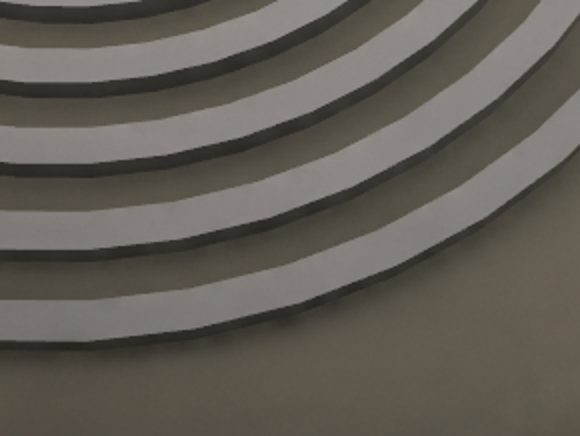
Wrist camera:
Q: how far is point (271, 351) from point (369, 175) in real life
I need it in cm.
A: The distance is about 1.2 cm.
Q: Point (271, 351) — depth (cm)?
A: About 6.4 cm from the camera.
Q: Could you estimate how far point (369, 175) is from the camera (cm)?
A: About 6.6 cm from the camera.
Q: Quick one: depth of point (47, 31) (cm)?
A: I'd estimate 7.2 cm.
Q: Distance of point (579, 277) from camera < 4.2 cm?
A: no
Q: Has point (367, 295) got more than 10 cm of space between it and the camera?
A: no
